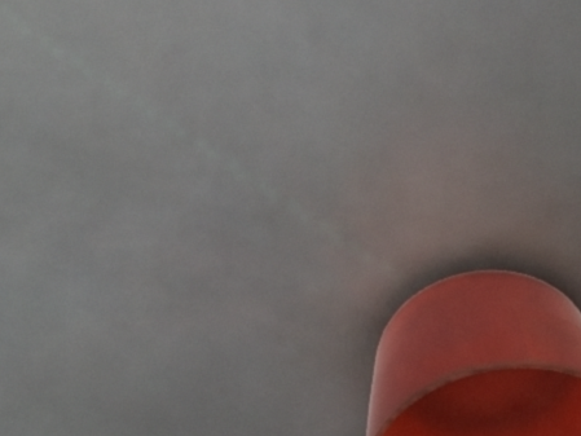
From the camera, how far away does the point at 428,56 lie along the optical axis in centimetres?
30.1

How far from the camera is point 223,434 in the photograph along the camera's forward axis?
0.35m

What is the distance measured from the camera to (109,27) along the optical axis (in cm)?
29.6

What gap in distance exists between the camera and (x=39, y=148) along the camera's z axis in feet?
1.02

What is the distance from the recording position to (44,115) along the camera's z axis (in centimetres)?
30.6

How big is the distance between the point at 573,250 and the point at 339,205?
51 mm

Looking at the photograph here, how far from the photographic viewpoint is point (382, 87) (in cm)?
30.5

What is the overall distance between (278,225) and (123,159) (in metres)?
0.04

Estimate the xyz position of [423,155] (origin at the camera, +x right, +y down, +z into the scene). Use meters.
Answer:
(0.027, -0.013, 0.314)

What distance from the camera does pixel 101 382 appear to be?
34.4 centimetres

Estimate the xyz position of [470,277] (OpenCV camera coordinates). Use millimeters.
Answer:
(37, 12, 322)

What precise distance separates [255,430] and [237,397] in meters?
0.01

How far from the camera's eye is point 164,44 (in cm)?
29.8

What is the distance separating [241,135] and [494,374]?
0.272 ft
